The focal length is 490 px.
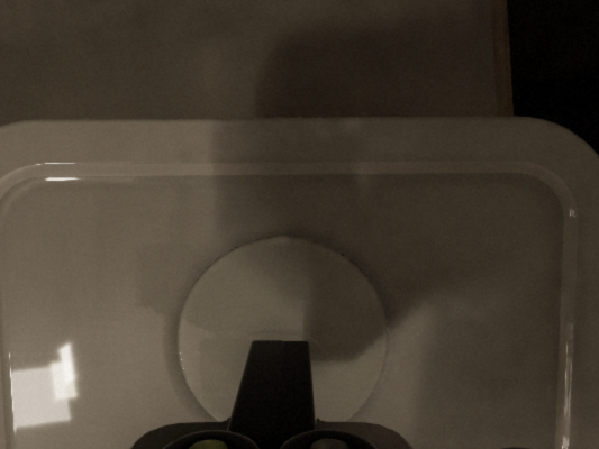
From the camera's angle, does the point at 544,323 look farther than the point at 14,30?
No

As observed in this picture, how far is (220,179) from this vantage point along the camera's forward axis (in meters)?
0.115

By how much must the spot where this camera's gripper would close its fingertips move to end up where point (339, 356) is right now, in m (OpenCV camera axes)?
(0.014, -0.002, 0.022)

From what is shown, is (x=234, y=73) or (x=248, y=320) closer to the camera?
(x=248, y=320)

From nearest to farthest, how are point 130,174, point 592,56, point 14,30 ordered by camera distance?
point 130,174
point 14,30
point 592,56

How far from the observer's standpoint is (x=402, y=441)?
63mm

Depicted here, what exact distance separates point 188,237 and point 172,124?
1.04 inches

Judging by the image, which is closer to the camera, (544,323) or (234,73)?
(544,323)

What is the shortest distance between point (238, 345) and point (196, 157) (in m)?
0.045

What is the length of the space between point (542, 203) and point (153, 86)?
0.705 feet

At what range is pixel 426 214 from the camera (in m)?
0.117

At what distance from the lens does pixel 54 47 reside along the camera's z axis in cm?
26.4

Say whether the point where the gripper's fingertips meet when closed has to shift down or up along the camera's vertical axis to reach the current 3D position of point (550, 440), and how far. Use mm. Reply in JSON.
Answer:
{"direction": "down", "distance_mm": 20}

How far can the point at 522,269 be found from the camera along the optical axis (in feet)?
0.391

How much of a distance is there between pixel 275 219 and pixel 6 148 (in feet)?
0.207

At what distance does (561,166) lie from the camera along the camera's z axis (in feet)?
0.379

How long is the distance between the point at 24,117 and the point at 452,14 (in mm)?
240

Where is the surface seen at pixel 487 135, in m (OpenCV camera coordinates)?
(0.043, -0.021, 0.114)

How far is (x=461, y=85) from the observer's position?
10.77 inches

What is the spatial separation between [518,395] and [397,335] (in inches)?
1.34

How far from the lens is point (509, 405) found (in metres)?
0.122

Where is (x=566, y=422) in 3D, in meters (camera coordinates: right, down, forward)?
(0.066, 0.049, 0.122)

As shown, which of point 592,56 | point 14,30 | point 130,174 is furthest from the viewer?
point 592,56

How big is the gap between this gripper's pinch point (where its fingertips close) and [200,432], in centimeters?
4.4

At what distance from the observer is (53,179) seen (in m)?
0.113

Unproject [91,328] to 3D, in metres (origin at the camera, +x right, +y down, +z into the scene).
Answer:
(-0.050, 0.025, 0.117)

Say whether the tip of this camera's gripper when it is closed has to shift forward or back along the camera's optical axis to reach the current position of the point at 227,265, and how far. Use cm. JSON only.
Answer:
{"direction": "forward", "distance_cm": 1.9}
